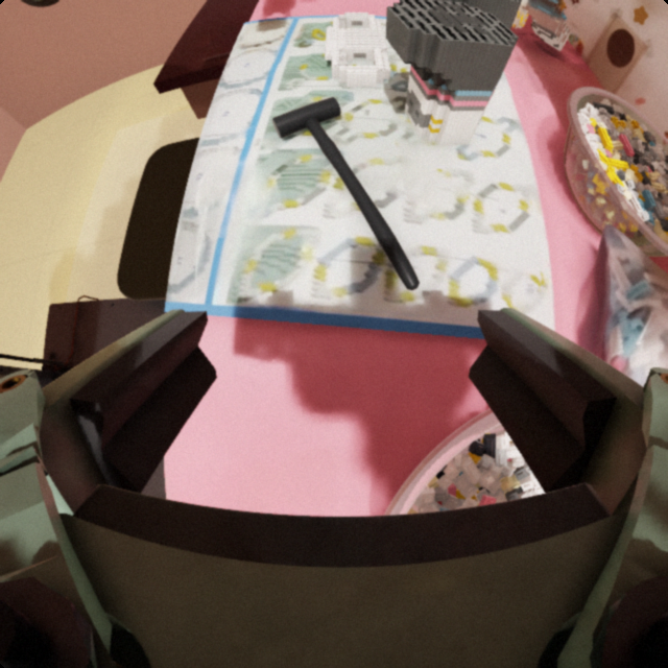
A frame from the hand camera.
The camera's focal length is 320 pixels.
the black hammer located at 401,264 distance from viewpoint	18.9 centimeters.
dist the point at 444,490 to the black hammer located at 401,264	13.0 centimeters.
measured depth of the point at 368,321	19.5 centimeters.
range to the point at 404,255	19.0 centimeters.
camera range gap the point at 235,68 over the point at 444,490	9.7 centimeters.
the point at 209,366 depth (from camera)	9.1 centimeters.
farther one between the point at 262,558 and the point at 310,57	The point at 310,57.
